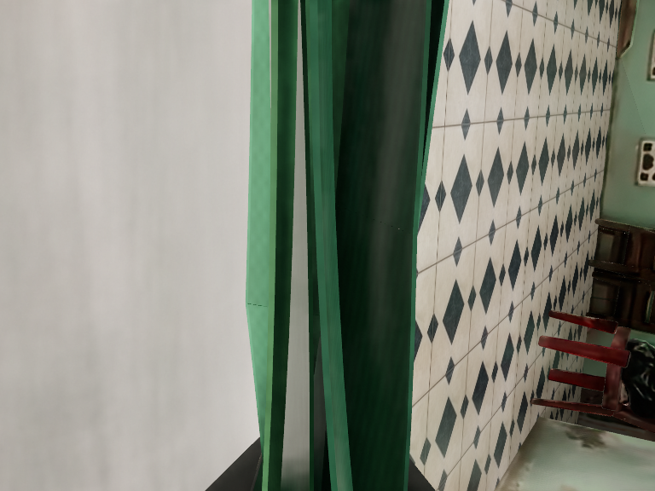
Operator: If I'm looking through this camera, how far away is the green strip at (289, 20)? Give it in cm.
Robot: Approx. 6 centimetres
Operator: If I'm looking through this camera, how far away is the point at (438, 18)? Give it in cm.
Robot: Approx. 7 centimetres
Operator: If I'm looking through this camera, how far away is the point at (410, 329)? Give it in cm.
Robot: Approx. 7 centimetres
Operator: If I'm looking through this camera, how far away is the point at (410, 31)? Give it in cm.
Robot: Approx. 7 centimetres
